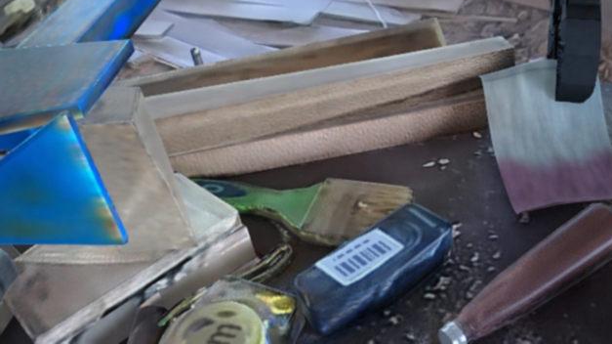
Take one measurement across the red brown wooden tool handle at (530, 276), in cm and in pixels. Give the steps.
True span ≈ 3.0 cm
Edge pixels: (518, 259), (548, 300)
Apparent span = √((548 − 518)² + (300 − 259)²) = 51 px
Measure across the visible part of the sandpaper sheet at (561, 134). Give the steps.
True span ≈ 9.3 cm
Edge pixels: (495, 151), (606, 123)
Apparent span = √((606 − 495)² + (151 − 123)²) = 114 px
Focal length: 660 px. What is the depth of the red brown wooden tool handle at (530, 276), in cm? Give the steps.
Distance = focal length × true span ÷ apparent span = 660 × 3.0 ÷ 51 = 38.8 cm
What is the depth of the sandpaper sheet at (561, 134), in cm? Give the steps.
Distance = focal length × true span ÷ apparent span = 660 × 9.3 ÷ 114 = 53.8 cm
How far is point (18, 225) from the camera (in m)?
0.205
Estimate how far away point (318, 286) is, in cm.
40.2
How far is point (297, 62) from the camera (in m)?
0.627
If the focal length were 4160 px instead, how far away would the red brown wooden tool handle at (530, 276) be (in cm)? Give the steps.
Distance = focal length × true span ÷ apparent span = 4160 × 3.0 ÷ 51 = 244.7 cm
